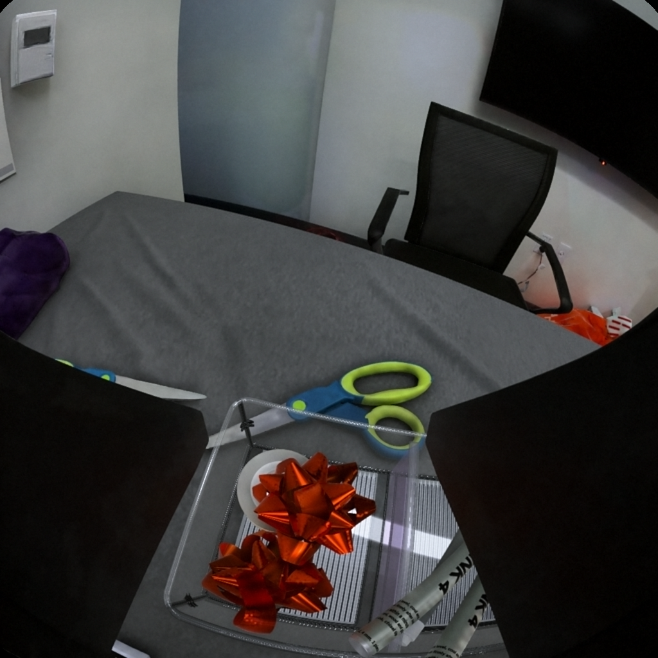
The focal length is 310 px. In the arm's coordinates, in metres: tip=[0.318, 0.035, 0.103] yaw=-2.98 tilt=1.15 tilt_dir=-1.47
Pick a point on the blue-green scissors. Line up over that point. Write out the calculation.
Blue-green scissors: pixel (318, 400)
Spot straight below the gripper: (301, 495)
Error right in the image ≈ 0.011 m
Error up in the image ≈ 0.084 m
Image right, in the arm's axes = (cos(yaw), sin(yaw)) = (cos(-2.98), sin(-2.98)) = (-0.987, -0.161)
Image up, in the arm's axes = (-sin(yaw), cos(yaw)) = (0.161, -0.987)
Move = error right * image right + error up * image up = 0.011 * (-0.987, -0.161) + 0.084 * (0.161, -0.987) = (0.003, -0.085) m
New position = tip + move = (0.318, 0.035) + (0.003, -0.085) = (0.321, -0.050) m
Distance to move = sqrt(0.003^2 + (-0.085)^2) = 0.085 m
Already lined up (within 0.02 m)? 0.085 >= 0.02, so no
